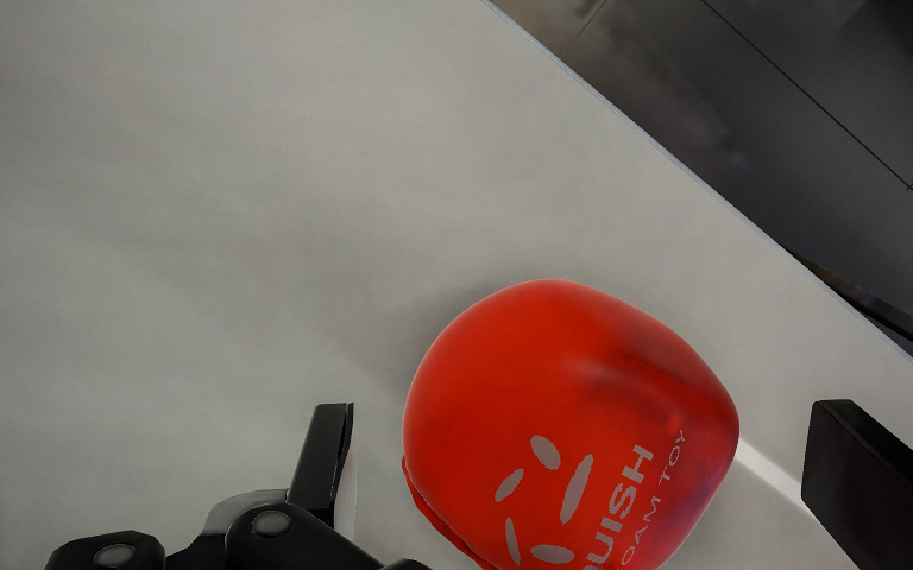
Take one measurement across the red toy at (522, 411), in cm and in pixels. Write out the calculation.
Physical size: about 5.5 cm
Edge pixels: (428, 349), (695, 527)
Size in the image = sqrt((695 - 428)^2 + (527 - 349)^2) = 321 px
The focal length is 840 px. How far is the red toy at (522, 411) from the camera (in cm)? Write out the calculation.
Depth = focal length * physical size / size in the image = 840 * 5.5 / 321 = 14.4 cm
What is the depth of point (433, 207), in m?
0.175
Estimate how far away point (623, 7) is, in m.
0.991
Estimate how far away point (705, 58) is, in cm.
101.1
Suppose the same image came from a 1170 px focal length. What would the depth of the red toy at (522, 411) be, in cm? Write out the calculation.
Depth = focal length * physical size / size in the image = 1170 * 5.5 / 321 = 20.0 cm
